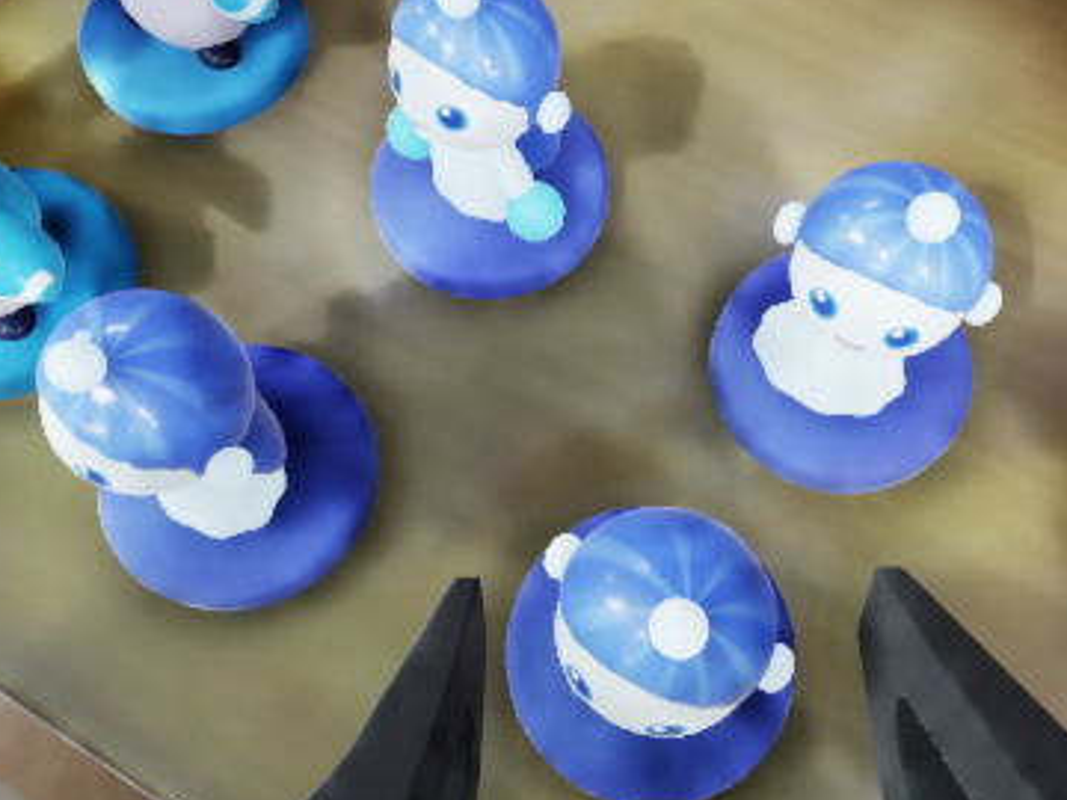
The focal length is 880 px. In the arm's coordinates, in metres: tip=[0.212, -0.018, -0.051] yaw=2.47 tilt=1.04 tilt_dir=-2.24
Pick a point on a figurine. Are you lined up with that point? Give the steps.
Figurine: at (223, 37)
Spot straight below the gripper: (669, 607)
Offset right in the image ≈ -0.081 m
Offset up in the image ≈ 0.108 m
Image right, in the arm's axes = (cos(yaw), sin(yaw)) = (cos(2.47), sin(2.47)) = (-0.783, 0.622)
Image up, in the arm's axes = (-sin(yaw), cos(yaw)) = (-0.622, -0.783)
Move = offset right × image right + offset up × image up = -0.081 × (-0.783, 0.622) + 0.108 × (-0.622, -0.783) = (-0.004, -0.135) m
Target = tip + move = (0.212, -0.018) + (-0.004, -0.135) = (0.208, -0.153) m
Distance to move = √((-0.004)² + (-0.135)²) = 0.135 m
Lined up (within 0.02 m)? 0.135 ≥ 0.02, so no
